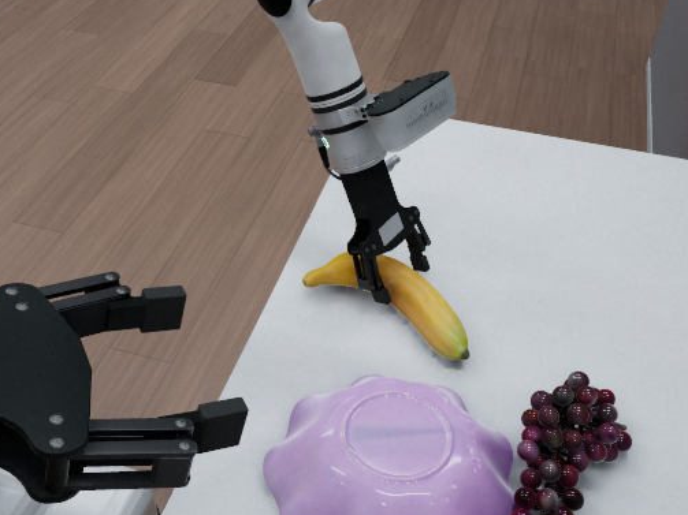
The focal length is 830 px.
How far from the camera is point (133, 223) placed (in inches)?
84.81

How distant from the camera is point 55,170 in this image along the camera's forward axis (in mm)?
2320

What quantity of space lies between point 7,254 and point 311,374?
147.1 centimetres

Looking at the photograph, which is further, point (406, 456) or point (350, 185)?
point (350, 185)

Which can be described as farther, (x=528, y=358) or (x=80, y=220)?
(x=80, y=220)

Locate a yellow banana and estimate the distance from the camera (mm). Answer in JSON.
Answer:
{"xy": [417, 312], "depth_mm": 852}

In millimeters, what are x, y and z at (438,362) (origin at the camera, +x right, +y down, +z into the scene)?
(95, 106, 837)

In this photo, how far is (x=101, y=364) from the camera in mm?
1782

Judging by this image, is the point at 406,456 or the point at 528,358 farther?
the point at 528,358

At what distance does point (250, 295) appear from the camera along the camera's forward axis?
1966 millimetres

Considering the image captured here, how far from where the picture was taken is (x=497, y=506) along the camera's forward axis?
68.2cm

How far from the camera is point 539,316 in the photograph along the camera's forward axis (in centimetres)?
89.5

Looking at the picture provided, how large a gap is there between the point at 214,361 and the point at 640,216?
1.045 m

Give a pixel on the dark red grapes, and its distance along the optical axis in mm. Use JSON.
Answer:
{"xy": [545, 413], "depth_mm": 707}

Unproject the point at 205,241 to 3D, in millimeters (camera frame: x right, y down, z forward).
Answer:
(-356, -42, 2112)

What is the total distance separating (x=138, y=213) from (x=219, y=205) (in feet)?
0.707

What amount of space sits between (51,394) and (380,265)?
62.7cm

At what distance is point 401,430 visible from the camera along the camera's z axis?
692mm

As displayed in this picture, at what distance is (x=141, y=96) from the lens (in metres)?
2.648
